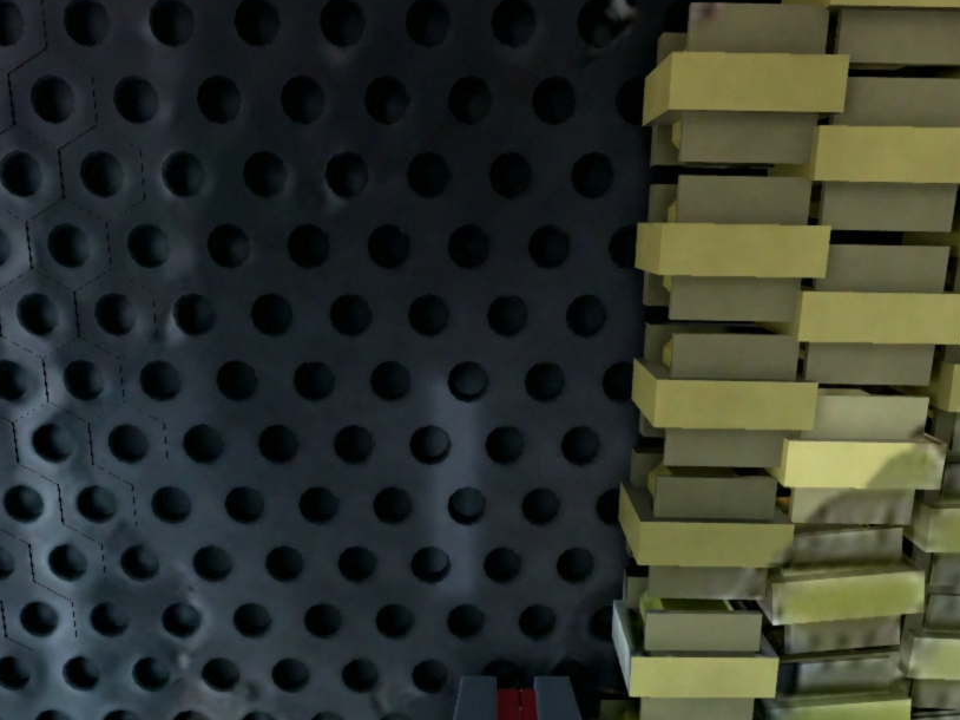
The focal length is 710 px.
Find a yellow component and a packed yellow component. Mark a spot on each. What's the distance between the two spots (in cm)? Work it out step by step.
Yellow component: pixel (705, 648), depth ≈ 8.6 cm
Packed yellow component: pixel (749, 247), depth ≈ 7.5 cm
Offset in the image plane ≈ 4.6 cm
Depth offset = 8.6 - 7.5 = 1.1 cm
Total distance = √(offset in the image plane² + depth offset²) = √(4.6² + 1.1²) = 4.7 cm
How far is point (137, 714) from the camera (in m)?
0.103
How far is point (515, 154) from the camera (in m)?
0.087
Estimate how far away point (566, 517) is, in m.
0.096
